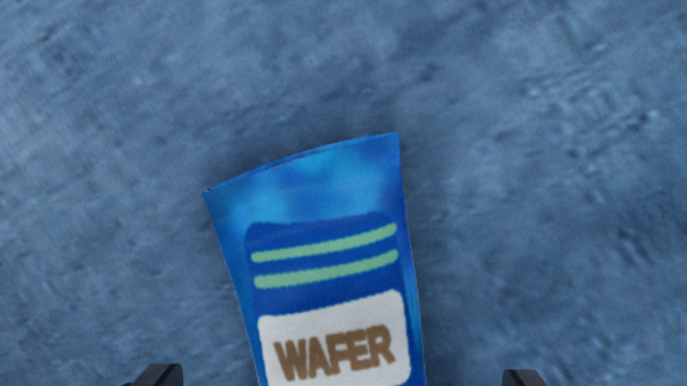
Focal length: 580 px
how far away is the blue snack packet located at (x=340, y=368) from the camera in this shot
A: 72.0 centimetres
B: 35.8 centimetres
C: 145.0 centimetres
D: 17.8 centimetres
Answer: D: 17.8 centimetres
I need to know if the spot at (x=263, y=302) is closer than 44 centimetres to the camera.
A: Yes
B: No
Answer: A: Yes
quick q: the spot at (x=235, y=361) under 9 centimetres from the cam?
A: Yes
B: No
Answer: B: No
Please tell me the depth of the spot at (x=567, y=319) as seen from the camera.
A: 28.9 centimetres
B: 19.9 centimetres
Answer: B: 19.9 centimetres
What is the Euclidean distance between the blue snack packet located at (x=340, y=368) and the spot at (x=389, y=125)?
A: 2.8 centimetres
B: 8.0 centimetres
C: 4.7 centimetres
D: 1.7 centimetres
Answer: B: 8.0 centimetres
